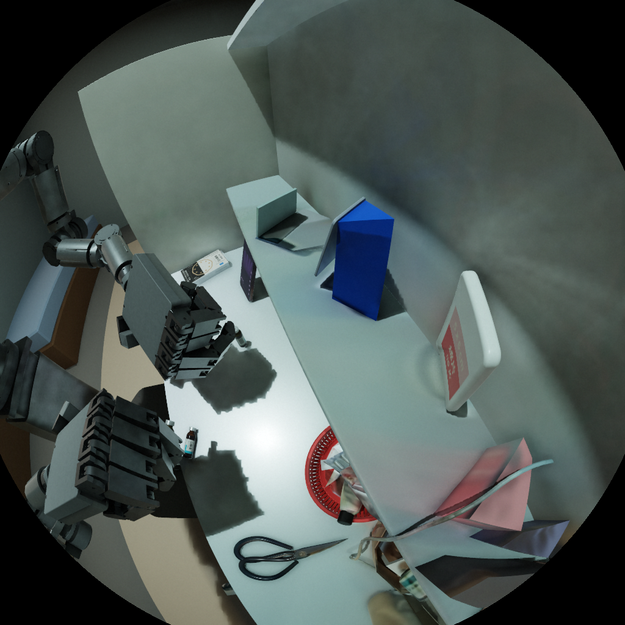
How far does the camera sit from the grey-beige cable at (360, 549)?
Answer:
181 mm
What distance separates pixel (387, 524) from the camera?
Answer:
143 mm
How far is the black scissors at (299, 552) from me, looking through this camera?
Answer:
239 mm
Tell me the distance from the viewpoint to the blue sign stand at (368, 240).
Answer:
209 mm
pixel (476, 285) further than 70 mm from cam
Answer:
yep
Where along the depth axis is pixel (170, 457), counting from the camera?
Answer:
221 mm
